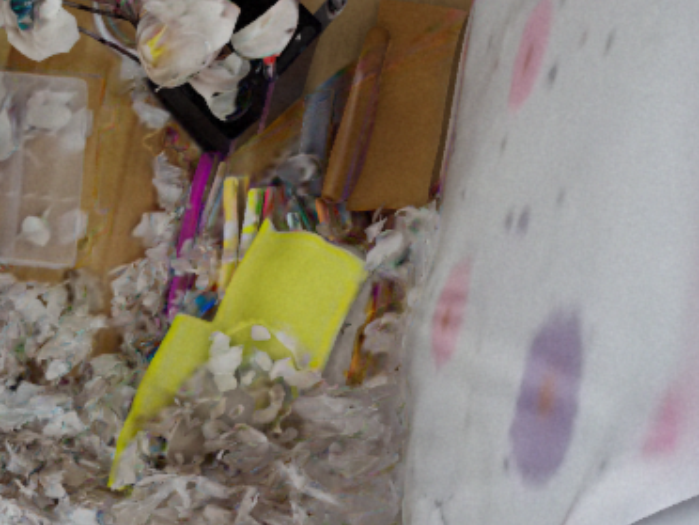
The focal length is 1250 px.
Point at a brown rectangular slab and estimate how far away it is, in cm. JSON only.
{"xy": [376, 149], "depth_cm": 97.8}
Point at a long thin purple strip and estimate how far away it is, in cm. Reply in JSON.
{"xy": [186, 247], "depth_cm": 94.6}
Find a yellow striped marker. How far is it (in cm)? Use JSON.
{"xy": [228, 253], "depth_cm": 94.9}
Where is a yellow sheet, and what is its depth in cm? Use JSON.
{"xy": [309, 313], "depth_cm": 92.4}
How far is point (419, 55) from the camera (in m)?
0.982
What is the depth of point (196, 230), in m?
0.956
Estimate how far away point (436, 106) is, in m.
0.974
